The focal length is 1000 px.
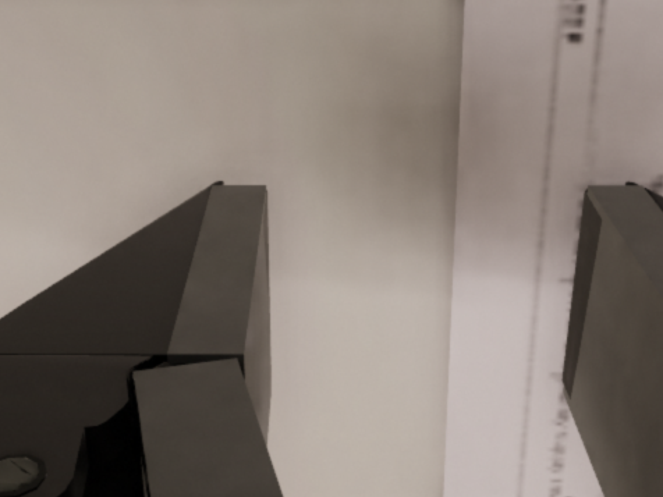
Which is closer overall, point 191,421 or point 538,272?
point 191,421

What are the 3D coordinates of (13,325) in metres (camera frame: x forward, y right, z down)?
(0.083, -0.026, 0.006)

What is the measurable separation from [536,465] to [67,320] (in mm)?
89

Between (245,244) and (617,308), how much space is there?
0.037 m

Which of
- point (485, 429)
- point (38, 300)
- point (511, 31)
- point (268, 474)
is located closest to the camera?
point (268, 474)

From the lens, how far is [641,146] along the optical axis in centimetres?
12.8

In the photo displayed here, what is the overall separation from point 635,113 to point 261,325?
58mm

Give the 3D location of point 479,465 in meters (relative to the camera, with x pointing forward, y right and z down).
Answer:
(0.151, 0.022, 0.033)

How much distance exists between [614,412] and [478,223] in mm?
39

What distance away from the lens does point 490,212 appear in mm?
133

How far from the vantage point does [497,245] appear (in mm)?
135

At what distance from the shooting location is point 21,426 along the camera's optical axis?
7.0 centimetres

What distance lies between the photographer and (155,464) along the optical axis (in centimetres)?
6.6

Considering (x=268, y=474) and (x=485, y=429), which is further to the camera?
(x=485, y=429)

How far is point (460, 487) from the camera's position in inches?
6.02

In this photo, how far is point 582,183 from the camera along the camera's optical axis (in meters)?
0.131

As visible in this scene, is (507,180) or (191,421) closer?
(191,421)

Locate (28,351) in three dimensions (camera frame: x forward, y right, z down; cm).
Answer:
(7.9, -2.4, 0.8)

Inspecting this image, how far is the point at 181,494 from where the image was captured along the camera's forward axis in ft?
0.206

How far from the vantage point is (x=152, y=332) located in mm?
82

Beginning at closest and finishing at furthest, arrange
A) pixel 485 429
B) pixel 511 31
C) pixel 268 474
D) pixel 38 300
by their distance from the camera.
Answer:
pixel 268 474 < pixel 38 300 < pixel 511 31 < pixel 485 429

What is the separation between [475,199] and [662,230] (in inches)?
1.38

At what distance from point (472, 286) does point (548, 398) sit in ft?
0.072
